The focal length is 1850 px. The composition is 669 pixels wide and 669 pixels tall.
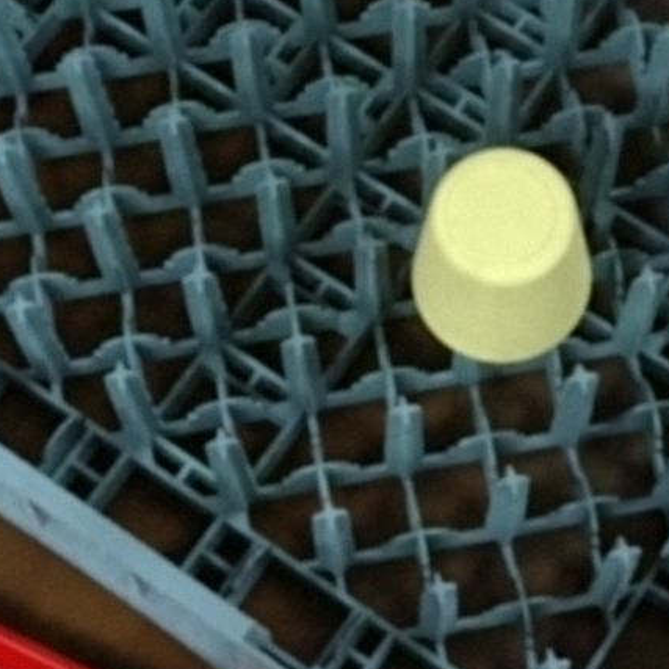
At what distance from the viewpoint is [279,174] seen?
2.831 feet

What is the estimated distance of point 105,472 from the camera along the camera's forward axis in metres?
0.843

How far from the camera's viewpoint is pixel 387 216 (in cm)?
86.0

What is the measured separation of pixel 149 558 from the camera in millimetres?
723

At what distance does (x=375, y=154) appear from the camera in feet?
2.925

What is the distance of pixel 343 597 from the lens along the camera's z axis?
2.622 feet

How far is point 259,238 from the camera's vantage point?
879 mm

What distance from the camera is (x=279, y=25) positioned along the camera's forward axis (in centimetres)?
91.8

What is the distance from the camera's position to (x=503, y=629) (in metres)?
0.812
